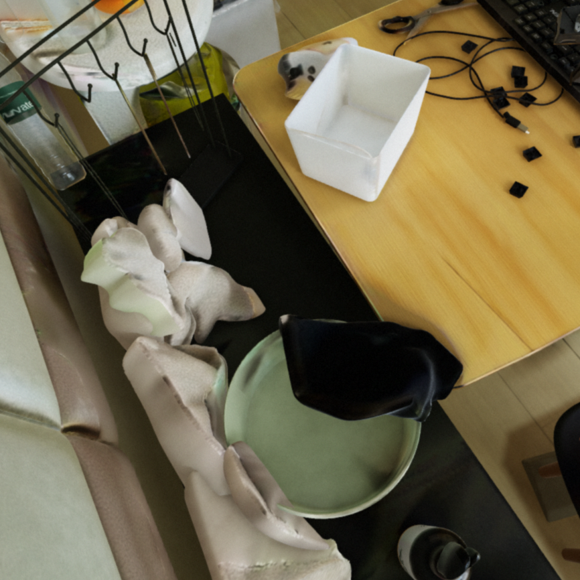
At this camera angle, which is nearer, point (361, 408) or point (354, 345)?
point (361, 408)

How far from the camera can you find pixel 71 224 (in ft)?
1.967

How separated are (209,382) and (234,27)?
109.0 cm

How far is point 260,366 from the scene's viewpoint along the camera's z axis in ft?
1.938

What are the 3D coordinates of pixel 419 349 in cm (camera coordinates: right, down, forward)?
(13.9, 6.3, 50.4)

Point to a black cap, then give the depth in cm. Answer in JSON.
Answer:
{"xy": [317, 362], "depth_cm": 49.1}

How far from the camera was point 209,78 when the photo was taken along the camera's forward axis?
99.9 cm

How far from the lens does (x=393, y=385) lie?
45.9cm

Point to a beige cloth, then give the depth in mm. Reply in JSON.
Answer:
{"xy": [307, 576], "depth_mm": 461}

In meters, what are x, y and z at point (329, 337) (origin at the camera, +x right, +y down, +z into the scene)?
(0.043, 0.051, 0.506)

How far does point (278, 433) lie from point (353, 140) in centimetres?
40.5

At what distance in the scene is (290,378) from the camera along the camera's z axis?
0.487 meters

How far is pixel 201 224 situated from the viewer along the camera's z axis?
679mm

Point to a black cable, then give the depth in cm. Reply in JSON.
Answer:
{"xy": [515, 123], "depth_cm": 64.3}

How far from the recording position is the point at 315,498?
1.780 ft

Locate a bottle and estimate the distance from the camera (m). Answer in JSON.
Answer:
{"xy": [447, 556], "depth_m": 0.338}

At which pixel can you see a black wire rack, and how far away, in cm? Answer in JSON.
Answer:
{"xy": [220, 164], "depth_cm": 76.2}

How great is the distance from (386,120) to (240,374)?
406 millimetres

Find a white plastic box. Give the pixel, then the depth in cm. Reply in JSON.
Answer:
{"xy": [350, 134], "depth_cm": 67.1}

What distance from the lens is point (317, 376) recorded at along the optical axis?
48.5 centimetres

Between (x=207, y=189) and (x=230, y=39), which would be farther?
(x=230, y=39)

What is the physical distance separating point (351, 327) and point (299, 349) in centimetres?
6.6

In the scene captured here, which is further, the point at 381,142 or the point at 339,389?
the point at 381,142
